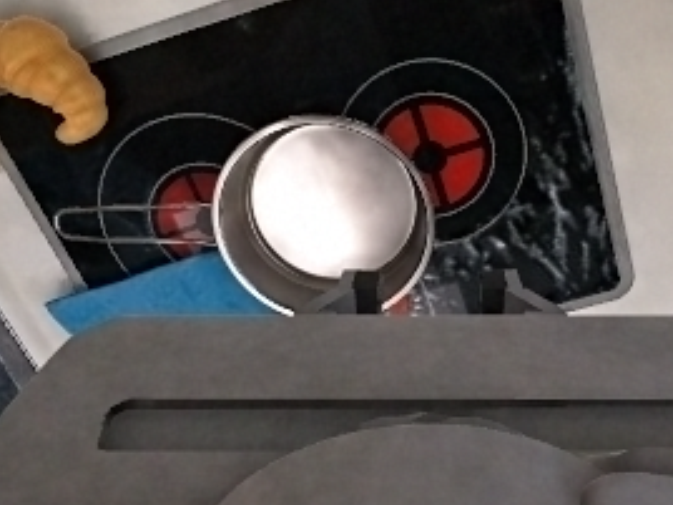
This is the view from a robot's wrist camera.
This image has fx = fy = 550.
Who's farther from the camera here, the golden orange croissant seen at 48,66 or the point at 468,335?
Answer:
I'd go with the golden orange croissant seen at 48,66.
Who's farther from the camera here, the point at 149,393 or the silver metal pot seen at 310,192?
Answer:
I'd go with the silver metal pot seen at 310,192.
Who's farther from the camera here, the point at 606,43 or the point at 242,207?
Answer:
I'd go with the point at 242,207.
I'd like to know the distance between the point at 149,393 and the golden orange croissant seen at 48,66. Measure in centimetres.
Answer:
Somewhere around 17.0 centimetres.
